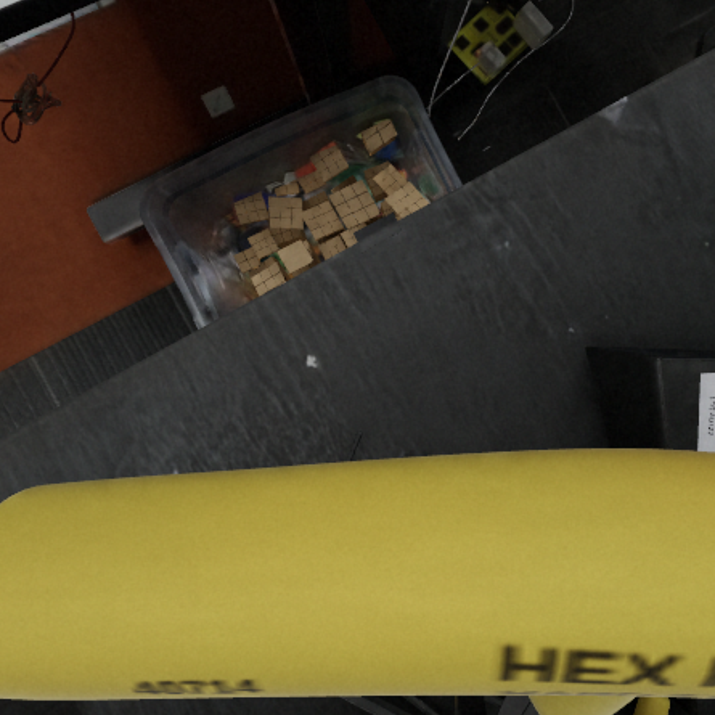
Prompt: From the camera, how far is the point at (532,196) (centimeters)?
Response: 24.8

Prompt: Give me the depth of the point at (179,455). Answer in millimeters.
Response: 279

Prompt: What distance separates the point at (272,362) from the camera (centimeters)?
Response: 27.0

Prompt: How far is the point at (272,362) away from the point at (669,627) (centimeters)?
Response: 24.3

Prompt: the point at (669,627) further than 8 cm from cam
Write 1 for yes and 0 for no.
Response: 0

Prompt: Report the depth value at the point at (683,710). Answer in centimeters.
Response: 27.2

